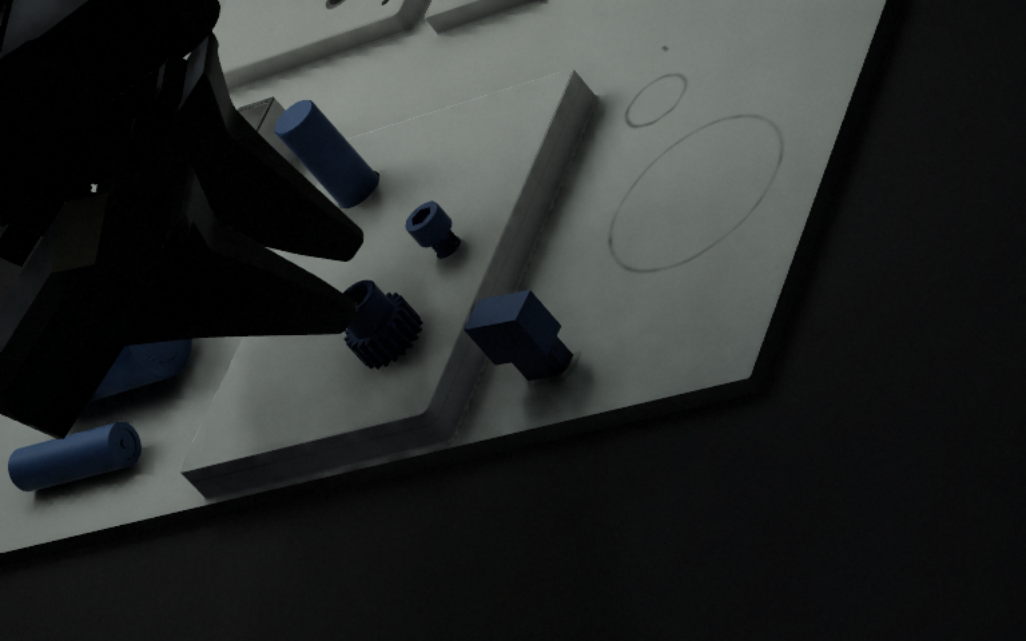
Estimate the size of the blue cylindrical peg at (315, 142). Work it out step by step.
Real size ≈ 3.9 cm
Endpoints: (286, 109), (366, 198)
Size in the image = √((366 - 286)² + (198 - 109)²) = 120 px
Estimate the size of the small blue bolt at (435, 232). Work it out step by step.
Real size ≈ 1.8 cm
Endpoints: (415, 209), (452, 252)
Size in the image = √((452 - 415)² + (252 - 209)²) = 57 px
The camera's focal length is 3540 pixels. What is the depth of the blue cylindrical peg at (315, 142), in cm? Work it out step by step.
Distance = focal length · real size / size in the image = 3540 · 3.9 / 120 = 115.0 cm
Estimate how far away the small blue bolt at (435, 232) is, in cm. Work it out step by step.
Distance = focal length · real size / size in the image = 3540 · 1.8 / 57 = 111.8 cm
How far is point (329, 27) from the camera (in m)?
1.284
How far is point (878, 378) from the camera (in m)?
0.960
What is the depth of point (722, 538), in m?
0.953
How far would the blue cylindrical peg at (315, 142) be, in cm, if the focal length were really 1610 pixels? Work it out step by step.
Distance = focal length · real size / size in the image = 1610 · 3.9 / 120 = 52.3 cm
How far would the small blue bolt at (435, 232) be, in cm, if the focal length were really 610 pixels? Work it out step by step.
Distance = focal length · real size / size in the image = 610 · 1.8 / 57 = 19.3 cm
